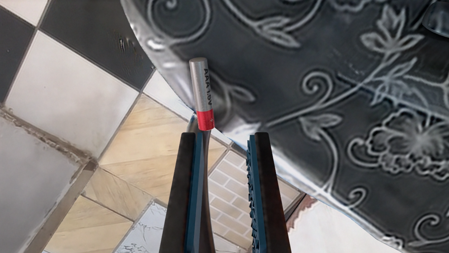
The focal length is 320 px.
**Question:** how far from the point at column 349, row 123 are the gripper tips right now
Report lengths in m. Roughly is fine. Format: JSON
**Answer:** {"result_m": 0.10}

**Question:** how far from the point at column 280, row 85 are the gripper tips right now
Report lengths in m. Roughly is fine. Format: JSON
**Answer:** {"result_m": 0.07}

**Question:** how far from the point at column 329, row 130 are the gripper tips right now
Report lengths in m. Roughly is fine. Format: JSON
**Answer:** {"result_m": 0.09}

